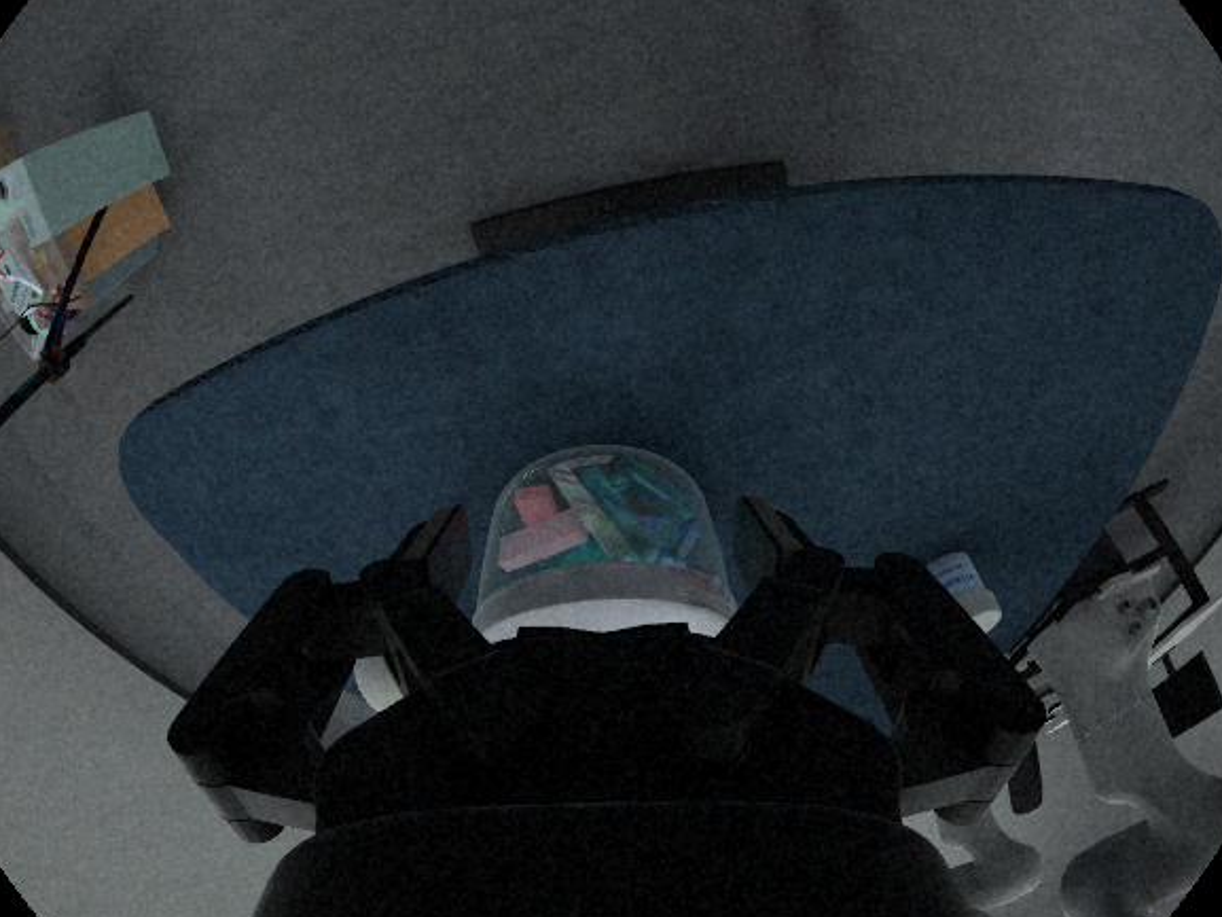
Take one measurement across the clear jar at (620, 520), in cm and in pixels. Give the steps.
Physical span ~ 8.3 cm
Edges: (489, 529), (709, 514)
Span in the image = sqrt((709 - 489)**2 + (529 - 514)**2) = 221 px
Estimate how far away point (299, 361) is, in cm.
16.5
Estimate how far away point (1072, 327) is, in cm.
15.8
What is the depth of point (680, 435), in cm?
19.6
